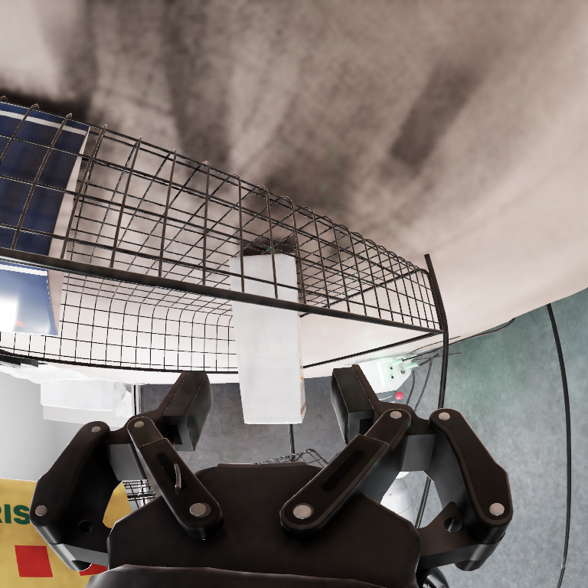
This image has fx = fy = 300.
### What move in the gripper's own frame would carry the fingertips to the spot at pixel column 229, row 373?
Left 1.7 inches, down 1.6 inches, forward 3.5 inches

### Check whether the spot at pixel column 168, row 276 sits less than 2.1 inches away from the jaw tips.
No

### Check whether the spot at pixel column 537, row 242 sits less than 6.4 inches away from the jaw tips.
No

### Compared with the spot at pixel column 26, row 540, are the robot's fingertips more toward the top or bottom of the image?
Top

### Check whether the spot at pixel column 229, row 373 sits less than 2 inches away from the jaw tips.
No

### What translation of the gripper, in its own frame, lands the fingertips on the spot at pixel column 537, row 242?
Right 9.1 inches, up 3.5 inches, forward 1.6 inches

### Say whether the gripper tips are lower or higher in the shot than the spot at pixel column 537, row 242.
Lower

